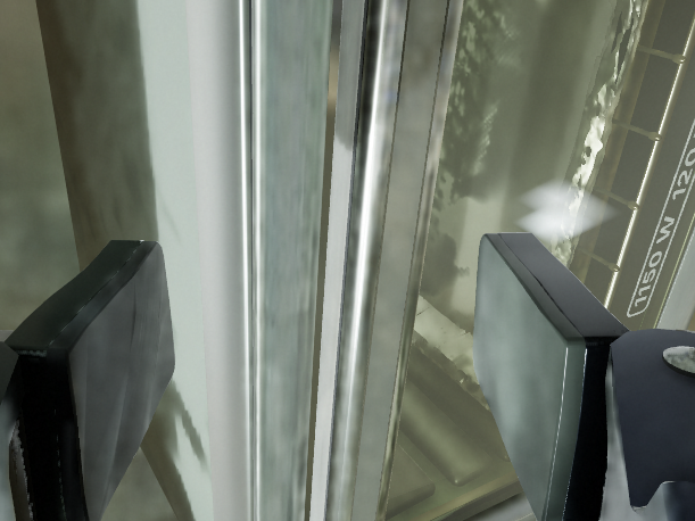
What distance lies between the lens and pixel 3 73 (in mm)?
612

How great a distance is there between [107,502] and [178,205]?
6.62 inches

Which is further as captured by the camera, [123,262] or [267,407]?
[267,407]

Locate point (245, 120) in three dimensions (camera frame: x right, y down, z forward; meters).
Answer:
(-0.027, -0.037, 0.176)

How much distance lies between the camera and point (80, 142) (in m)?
0.339

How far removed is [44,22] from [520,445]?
348 mm

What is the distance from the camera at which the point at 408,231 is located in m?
0.142

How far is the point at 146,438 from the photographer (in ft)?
1.240

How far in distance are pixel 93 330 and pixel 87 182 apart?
306 mm

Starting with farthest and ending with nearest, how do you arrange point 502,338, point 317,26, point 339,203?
point 317,26 > point 339,203 > point 502,338

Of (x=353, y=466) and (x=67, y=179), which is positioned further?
(x=67, y=179)

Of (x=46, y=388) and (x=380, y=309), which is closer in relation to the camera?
(x=46, y=388)

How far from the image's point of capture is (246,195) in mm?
187

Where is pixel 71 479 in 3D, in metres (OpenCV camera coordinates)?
(-0.026, 0.021, 0.064)

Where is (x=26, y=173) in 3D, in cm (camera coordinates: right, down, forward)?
(-28.6, -7.7, 59.7)

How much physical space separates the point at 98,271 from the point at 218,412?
6.75 inches

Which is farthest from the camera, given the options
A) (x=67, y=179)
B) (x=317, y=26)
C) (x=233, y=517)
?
(x=67, y=179)

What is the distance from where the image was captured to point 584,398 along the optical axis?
0.062m

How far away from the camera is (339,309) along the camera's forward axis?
150mm

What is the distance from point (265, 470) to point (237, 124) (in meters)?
0.126

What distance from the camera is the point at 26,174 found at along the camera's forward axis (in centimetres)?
59.6

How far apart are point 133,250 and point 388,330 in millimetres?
79

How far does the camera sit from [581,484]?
0.066m
